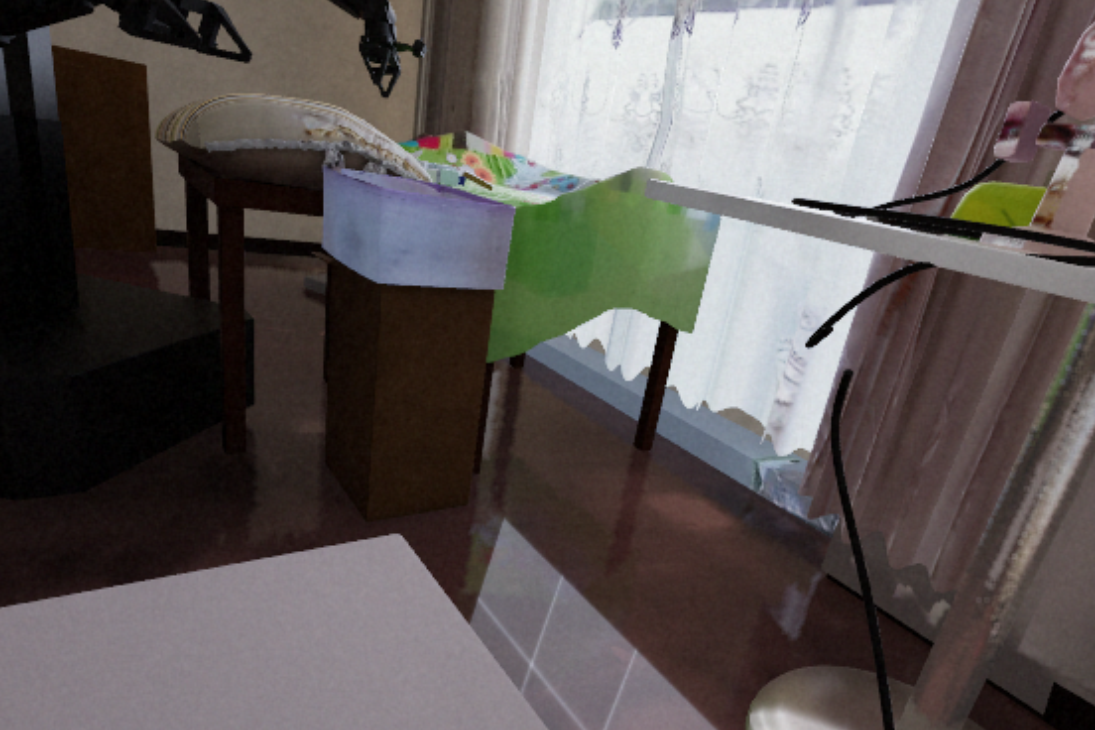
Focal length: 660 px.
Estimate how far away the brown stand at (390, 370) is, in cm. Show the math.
True size ≈ 45.2 cm
Edges: (371, 521), (401, 285)
Apparent size = √((401 − 371)² + (521 − 285)²) = 238 px
Distance = focal length × true size ÷ apparent size = 660 × 45.2 ÷ 238 = 125.3 cm
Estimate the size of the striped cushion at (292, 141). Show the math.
True size ≈ 52.4 cm
Edges: (160, 122), (414, 159)
Apparent size = √((414 − 160)² + (159 − 122)²) = 257 px
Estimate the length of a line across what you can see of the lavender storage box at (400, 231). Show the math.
True size ≈ 35.0 cm
Edges: (323, 219), (509, 248)
Apparent size = √((509 − 323)² + (248 − 219)²) = 188 px
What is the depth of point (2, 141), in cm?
112.1
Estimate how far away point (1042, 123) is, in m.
0.549
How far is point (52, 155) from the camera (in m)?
1.214
